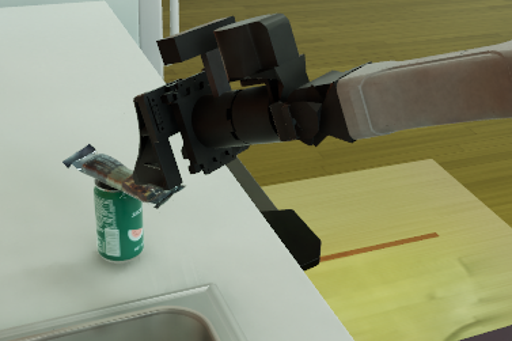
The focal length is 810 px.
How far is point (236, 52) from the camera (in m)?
0.757
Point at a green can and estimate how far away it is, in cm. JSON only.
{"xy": [112, 227], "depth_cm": 97.4}
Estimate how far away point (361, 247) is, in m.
2.593
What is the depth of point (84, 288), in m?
0.953
